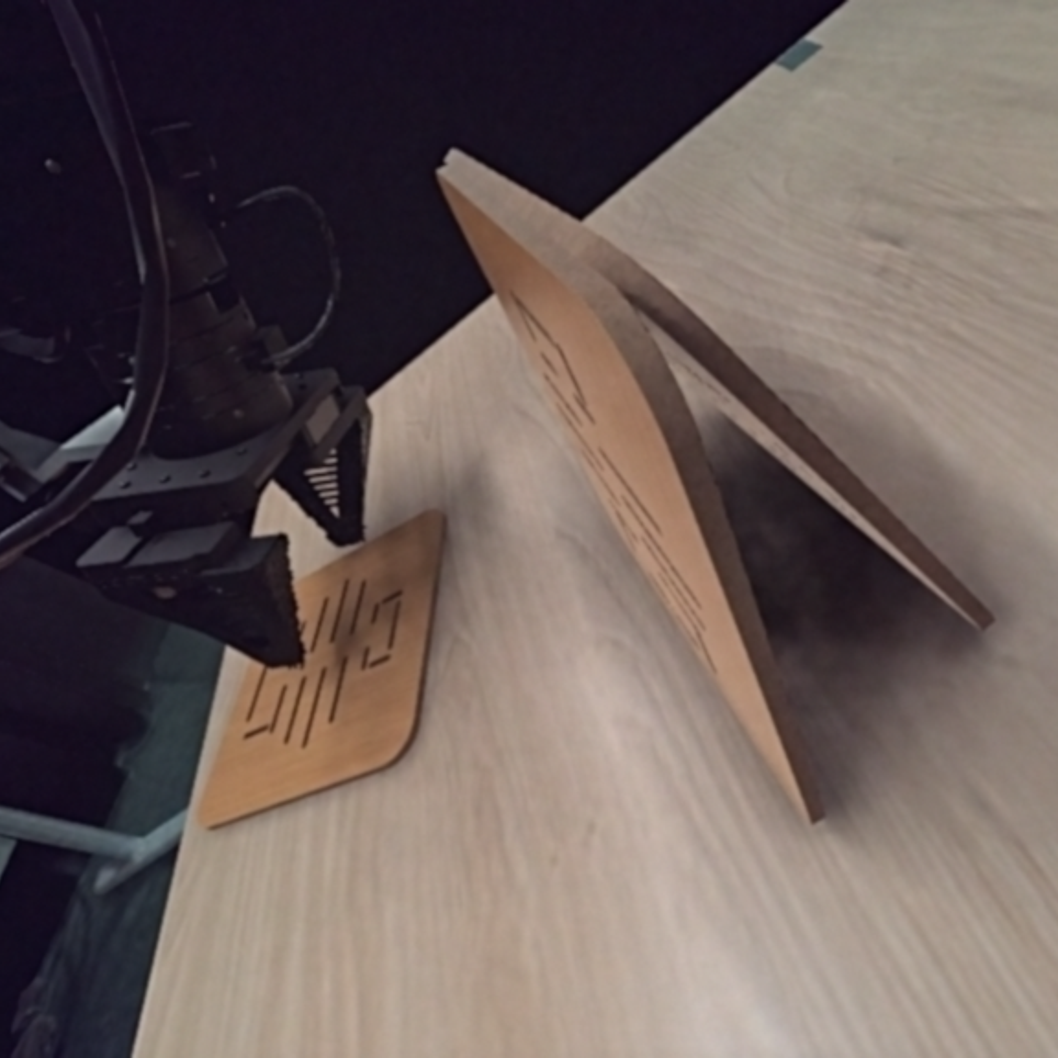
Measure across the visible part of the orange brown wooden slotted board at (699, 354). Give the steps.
Actual size ≈ 13.7 cm
Endpoints: (502, 176), (995, 620)
Size in the image = √((995 - 502)² + (620 - 176)²) = 663 px
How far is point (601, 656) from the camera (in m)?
0.223
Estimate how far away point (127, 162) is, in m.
0.121
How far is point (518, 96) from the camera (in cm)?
113.4
